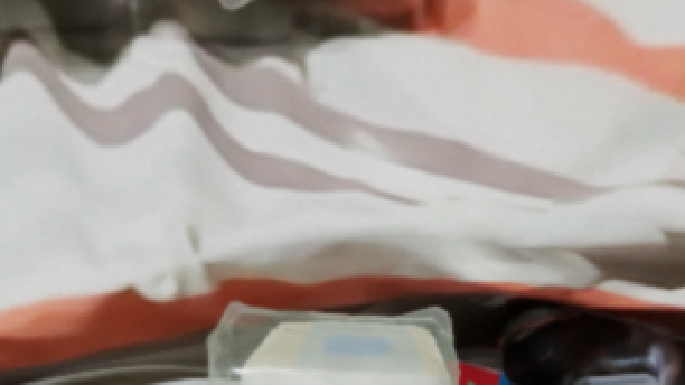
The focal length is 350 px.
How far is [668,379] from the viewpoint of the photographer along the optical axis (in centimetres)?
16.2

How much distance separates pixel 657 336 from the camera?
0.176 metres

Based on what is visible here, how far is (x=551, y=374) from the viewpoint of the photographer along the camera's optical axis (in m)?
0.177

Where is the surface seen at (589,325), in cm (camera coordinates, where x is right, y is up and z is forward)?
(14.8, -8.2, 18.1)

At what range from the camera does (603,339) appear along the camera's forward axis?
17.5 centimetres

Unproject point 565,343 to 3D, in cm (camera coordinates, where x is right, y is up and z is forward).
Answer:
(13.1, -9.1, 17.8)

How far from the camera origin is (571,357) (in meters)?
0.175

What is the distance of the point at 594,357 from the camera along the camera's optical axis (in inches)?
6.82

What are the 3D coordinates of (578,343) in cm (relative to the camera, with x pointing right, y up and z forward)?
(13.9, -9.1, 17.7)

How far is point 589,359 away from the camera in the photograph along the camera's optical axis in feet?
0.568

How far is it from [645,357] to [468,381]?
105 mm

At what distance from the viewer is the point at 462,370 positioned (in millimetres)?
226

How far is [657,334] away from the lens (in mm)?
177
